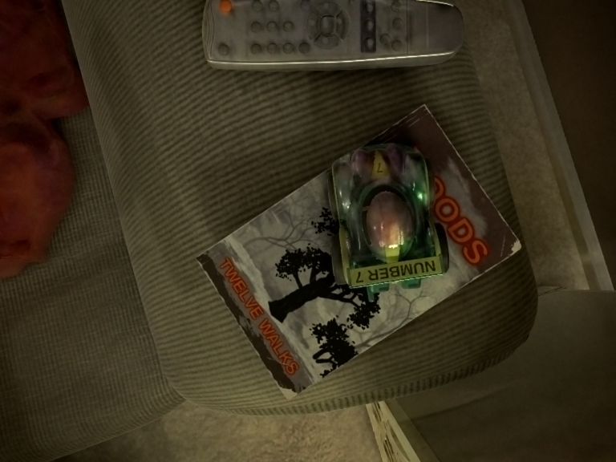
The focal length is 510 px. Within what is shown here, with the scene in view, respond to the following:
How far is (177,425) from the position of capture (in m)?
0.986

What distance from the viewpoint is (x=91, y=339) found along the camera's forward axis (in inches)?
23.70

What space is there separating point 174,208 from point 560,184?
88.2 cm

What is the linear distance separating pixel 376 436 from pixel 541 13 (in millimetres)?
834

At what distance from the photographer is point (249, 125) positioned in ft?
1.155

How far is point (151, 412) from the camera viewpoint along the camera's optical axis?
607 millimetres

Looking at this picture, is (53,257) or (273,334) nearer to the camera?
(273,334)

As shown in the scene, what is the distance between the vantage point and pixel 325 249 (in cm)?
31.5

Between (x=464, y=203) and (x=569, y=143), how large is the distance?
2.576 feet

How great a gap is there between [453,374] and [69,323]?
0.455 metres

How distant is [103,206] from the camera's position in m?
0.617

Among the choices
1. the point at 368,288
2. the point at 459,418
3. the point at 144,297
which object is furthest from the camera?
the point at 144,297

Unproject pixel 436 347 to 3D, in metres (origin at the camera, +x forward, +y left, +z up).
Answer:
(0.345, -0.087, -0.079)

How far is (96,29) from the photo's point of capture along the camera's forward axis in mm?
412

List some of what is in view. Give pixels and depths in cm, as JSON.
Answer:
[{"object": "small green car", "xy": [374, 245], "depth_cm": 26.8}]

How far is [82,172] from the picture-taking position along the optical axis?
0.623 meters

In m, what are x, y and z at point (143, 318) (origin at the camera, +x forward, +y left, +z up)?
(0.602, 0.195, -0.104)

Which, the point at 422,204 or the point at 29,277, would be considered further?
the point at 29,277
